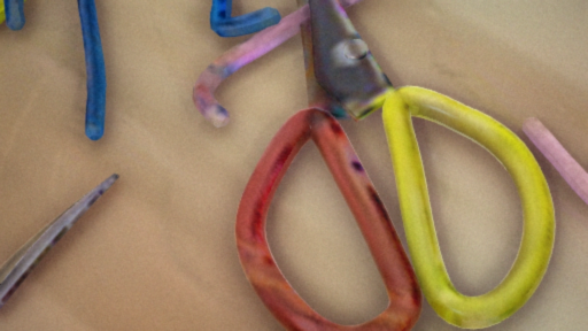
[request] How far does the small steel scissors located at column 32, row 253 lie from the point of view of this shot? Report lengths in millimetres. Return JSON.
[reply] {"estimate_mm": 402}
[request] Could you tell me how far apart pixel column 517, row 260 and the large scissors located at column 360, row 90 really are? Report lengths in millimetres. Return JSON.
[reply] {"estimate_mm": 80}
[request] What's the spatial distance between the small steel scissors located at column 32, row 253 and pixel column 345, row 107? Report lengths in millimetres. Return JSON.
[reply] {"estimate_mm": 111}
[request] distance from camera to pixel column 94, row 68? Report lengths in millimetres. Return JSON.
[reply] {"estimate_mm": 440}
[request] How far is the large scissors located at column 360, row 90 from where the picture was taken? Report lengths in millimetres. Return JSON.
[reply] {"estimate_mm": 421}
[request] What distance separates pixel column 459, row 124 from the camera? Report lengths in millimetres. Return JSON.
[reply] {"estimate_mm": 411}
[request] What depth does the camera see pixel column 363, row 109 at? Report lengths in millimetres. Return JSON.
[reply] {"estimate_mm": 417}
